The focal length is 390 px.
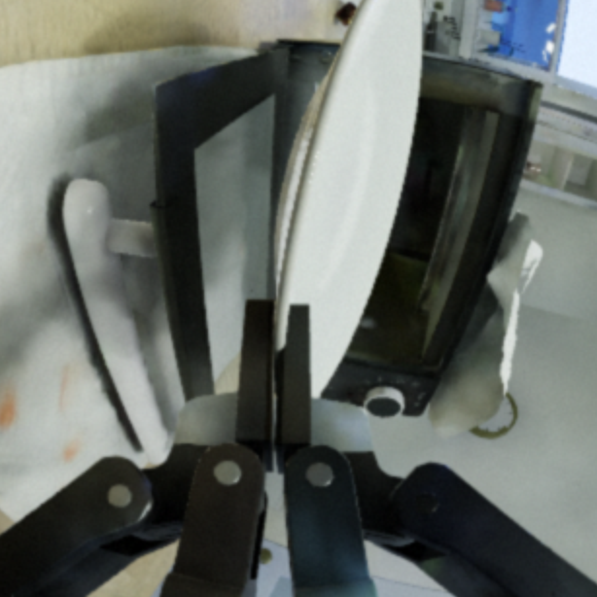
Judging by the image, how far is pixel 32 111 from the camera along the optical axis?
103mm

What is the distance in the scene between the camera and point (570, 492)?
1.34 m

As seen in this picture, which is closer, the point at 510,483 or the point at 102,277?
the point at 102,277

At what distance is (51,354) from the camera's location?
156mm

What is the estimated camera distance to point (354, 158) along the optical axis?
5.97 inches

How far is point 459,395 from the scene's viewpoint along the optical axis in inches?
14.40

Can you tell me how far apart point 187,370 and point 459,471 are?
1.70m

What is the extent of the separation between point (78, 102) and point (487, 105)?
0.806 feet

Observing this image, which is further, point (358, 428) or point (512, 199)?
point (512, 199)

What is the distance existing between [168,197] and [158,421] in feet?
0.49

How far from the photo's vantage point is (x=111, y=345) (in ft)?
0.52

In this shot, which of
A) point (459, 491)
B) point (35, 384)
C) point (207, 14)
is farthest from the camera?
point (207, 14)

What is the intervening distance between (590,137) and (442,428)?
1765 millimetres

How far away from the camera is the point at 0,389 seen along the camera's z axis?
5.12 inches

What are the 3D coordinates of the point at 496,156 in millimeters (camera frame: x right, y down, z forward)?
(144, -96, 239)

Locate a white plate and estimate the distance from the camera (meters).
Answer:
(321, 191), 0.124 meters

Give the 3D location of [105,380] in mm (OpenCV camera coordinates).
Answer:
(-107, 50, 198)

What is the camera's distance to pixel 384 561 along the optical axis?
3.903 feet
